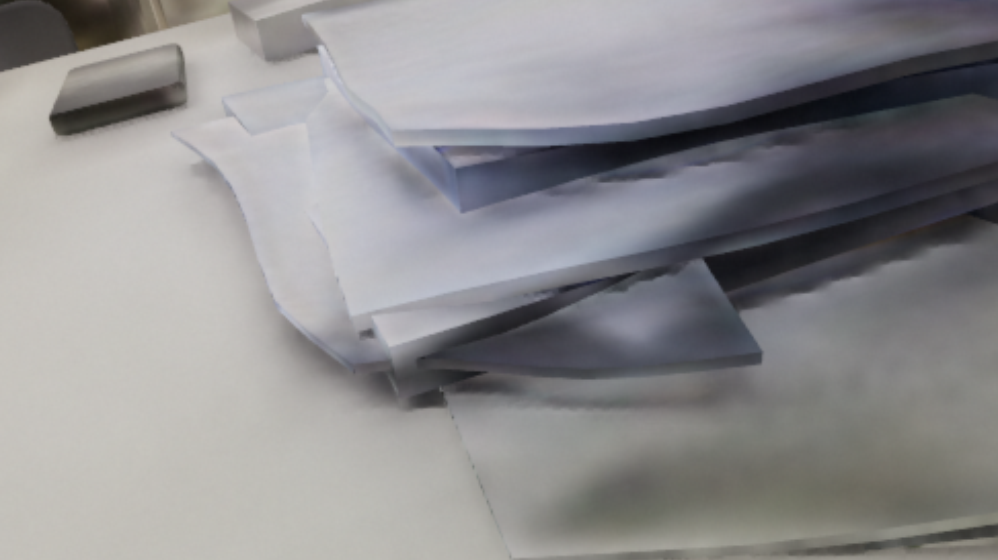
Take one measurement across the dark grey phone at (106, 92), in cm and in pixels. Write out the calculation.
Real span ≈ 8.2 cm
Endpoints: (53, 106), (184, 73)
Span in the image = √((184 - 53)² + (106 - 73)²) = 135 px
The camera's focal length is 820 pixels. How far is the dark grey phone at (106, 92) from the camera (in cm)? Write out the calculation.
Depth = focal length · real span / span in the image = 820 · 8.2 / 135 = 49.8 cm
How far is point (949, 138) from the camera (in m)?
0.22
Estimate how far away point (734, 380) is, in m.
0.19
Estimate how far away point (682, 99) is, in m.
0.23
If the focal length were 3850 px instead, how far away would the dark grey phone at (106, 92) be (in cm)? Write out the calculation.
Depth = focal length · real span / span in the image = 3850 · 8.2 / 135 = 233.9 cm
